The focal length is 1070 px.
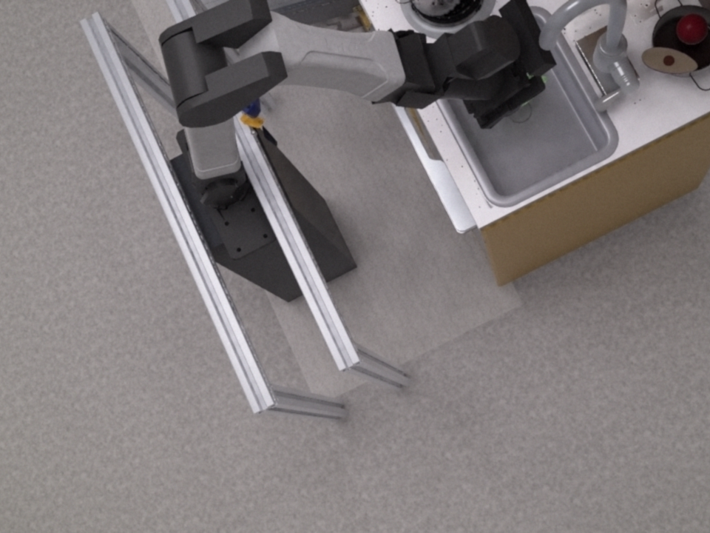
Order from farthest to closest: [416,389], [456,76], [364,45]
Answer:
[416,389] > [456,76] > [364,45]

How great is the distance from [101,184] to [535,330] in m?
0.854

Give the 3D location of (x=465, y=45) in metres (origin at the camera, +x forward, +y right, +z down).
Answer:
(1.184, 0.123, -0.245)

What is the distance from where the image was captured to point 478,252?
1870 millimetres

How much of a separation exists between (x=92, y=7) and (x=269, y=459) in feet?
3.095

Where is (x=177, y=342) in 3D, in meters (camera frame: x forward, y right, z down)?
(1.939, -0.322, 0.138)

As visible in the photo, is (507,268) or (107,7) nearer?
(507,268)

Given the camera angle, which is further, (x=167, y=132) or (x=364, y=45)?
(x=167, y=132)

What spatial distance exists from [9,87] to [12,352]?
1.702 feet

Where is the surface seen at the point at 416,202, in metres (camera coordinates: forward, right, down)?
(1.904, 0.110, -0.114)

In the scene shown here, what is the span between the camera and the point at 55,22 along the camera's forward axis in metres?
2.091

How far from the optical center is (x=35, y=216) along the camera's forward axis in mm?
2030

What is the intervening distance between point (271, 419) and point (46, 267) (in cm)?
52.4

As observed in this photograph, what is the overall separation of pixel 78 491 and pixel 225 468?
27.7cm

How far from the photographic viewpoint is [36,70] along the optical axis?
6.828 ft

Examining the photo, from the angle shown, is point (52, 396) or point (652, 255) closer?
point (652, 255)

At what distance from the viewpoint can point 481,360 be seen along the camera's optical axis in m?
1.838

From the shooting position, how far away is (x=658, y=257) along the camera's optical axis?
1.814 metres

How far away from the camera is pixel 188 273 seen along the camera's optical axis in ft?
6.422

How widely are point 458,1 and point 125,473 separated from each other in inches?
41.41

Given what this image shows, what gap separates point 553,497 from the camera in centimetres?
178.0

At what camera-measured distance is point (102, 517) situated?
191.0cm

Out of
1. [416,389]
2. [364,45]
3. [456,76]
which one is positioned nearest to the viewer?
[364,45]
